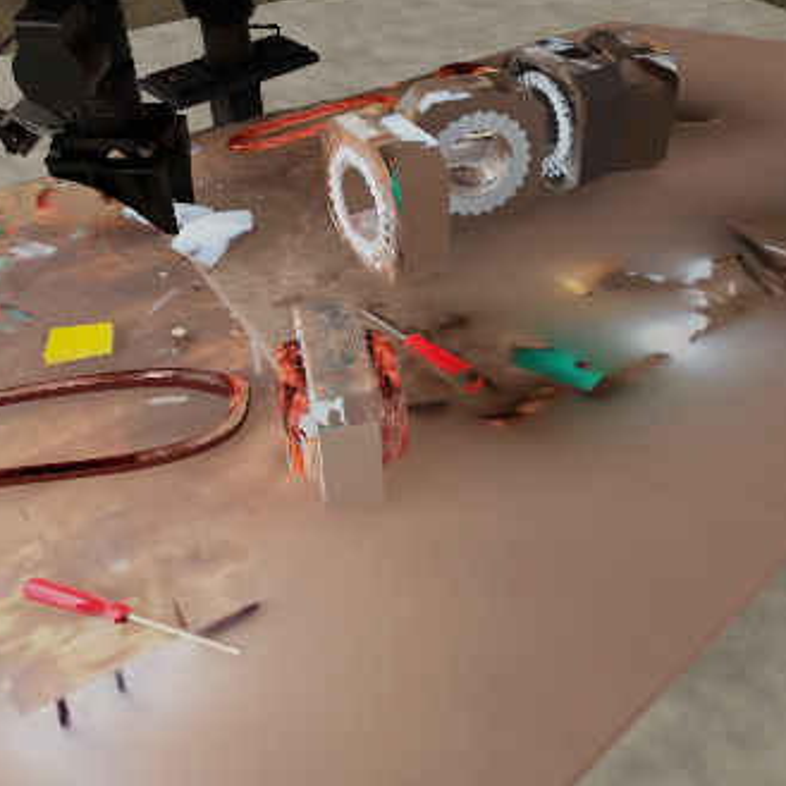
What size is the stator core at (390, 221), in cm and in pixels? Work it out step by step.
Actual size ≈ 16.6 cm
Edge pixels: (381, 103), (396, 286)
Size in pixels = √((396 - 381)² + (286 - 103)²) = 184 px
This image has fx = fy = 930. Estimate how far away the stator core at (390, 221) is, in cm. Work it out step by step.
Distance = focal length · actual size / size in pixels = 930 · 16.6 / 184 = 83.9 cm
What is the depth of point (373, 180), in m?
0.80
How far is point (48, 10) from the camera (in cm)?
68.7
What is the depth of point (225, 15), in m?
1.18
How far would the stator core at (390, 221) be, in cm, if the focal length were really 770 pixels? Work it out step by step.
Distance = focal length · actual size / size in pixels = 770 · 16.6 / 184 = 69.5 cm
